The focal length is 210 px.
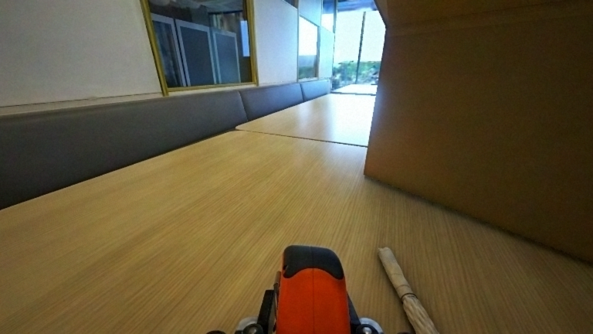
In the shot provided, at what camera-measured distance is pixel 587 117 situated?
21.6 centimetres

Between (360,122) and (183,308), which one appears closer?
(183,308)

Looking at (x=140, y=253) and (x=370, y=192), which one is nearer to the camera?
(x=140, y=253)

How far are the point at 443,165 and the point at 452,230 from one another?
96 mm

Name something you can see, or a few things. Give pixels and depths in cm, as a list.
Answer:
- white rope [415,309]: 18.1 cm

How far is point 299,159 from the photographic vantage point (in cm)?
52.6

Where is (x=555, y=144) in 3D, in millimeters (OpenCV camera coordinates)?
(293, -25, 237)

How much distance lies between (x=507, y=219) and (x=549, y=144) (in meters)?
0.108

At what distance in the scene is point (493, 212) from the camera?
0.966 feet

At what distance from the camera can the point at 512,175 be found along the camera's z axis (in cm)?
27.0

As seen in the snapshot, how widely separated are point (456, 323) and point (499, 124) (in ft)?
0.786

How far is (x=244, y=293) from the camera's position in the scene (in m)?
0.207

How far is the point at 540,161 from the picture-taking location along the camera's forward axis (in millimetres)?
248

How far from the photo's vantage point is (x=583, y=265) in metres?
0.241

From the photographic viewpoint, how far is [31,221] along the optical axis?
0.302 meters

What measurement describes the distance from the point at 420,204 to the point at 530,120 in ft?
0.560

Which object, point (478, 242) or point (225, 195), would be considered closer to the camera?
point (478, 242)

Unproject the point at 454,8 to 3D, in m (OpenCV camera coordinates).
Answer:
(0.199, -0.200, 0.264)
